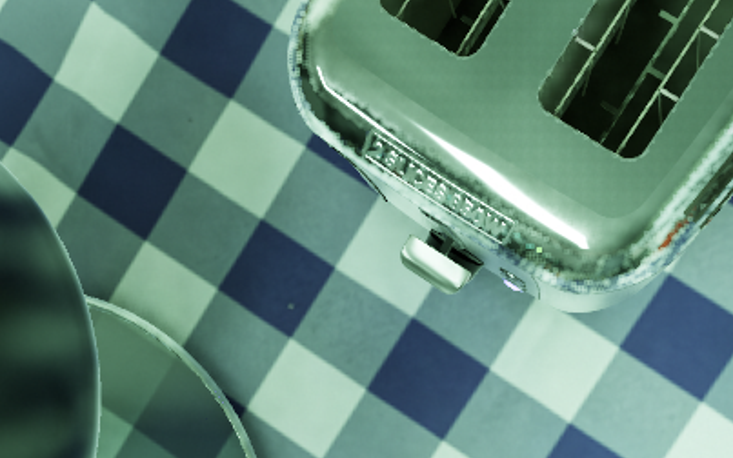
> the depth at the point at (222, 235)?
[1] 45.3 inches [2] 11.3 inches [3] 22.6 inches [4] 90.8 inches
3
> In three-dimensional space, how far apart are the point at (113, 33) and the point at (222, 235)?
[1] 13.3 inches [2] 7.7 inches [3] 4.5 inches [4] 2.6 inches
3
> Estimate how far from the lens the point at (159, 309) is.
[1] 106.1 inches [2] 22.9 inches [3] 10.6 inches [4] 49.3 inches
2
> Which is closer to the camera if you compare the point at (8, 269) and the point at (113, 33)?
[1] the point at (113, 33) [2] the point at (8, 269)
2
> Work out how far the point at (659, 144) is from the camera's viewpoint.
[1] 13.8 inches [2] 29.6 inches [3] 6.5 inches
1
